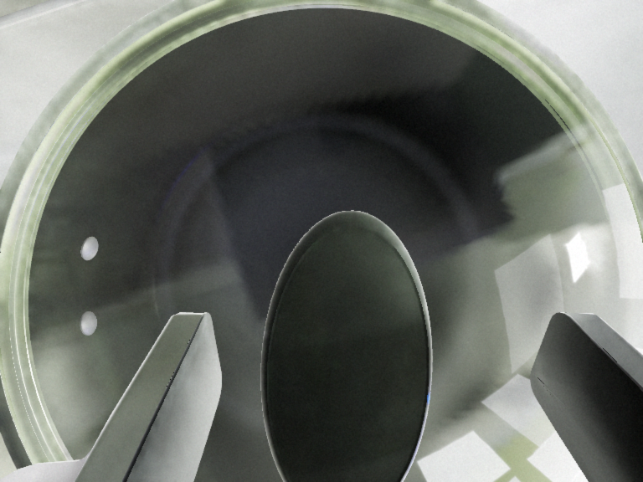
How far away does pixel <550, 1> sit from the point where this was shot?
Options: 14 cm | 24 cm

24 cm

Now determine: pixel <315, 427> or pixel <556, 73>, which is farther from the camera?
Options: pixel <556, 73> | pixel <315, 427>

pixel <556, 73>

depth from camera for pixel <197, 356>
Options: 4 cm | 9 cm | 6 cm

6 cm

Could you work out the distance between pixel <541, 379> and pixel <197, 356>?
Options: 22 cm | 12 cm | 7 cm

7 cm

